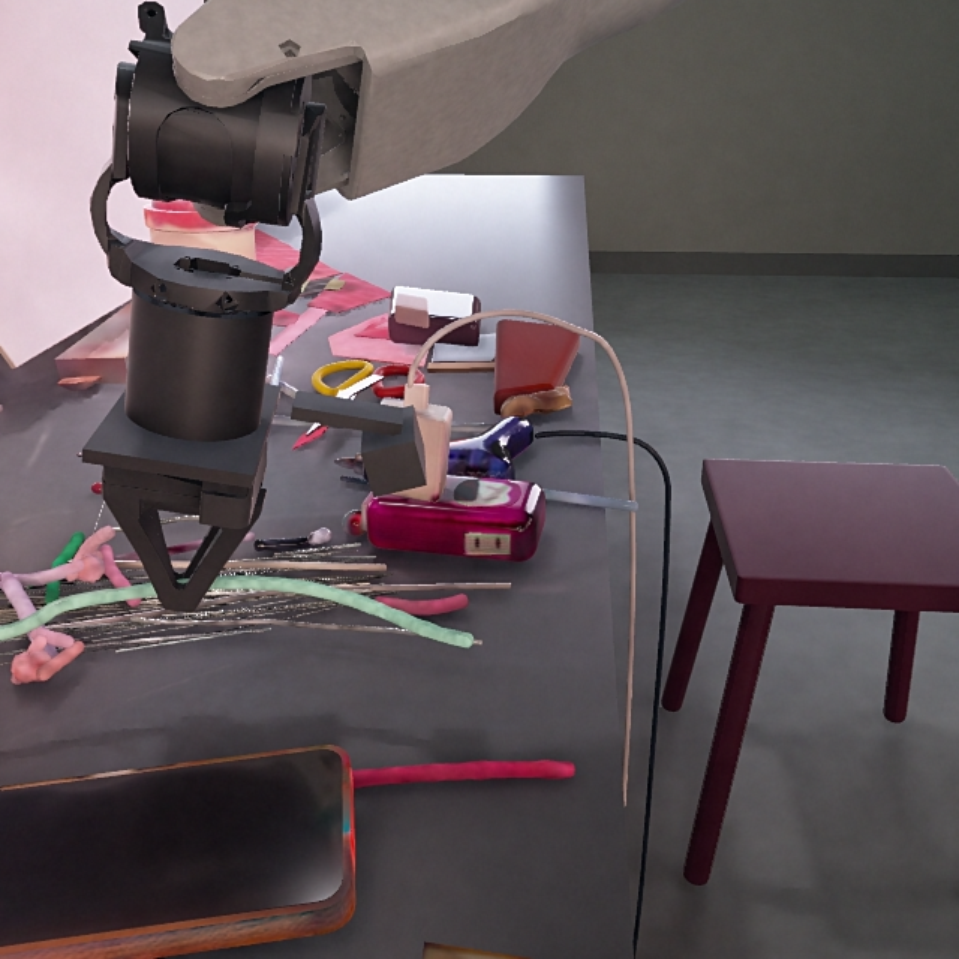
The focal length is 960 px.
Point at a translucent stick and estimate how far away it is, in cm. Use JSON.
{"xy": [565, 496], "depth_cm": 66.5}
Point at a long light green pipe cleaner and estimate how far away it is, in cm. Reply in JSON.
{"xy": [246, 582], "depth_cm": 45.5}
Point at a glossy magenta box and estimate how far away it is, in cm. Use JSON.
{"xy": [501, 529], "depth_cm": 57.6}
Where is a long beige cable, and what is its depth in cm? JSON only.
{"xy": [411, 378], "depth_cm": 57.4}
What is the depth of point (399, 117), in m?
0.380
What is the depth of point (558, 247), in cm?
145.6
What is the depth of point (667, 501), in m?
0.782
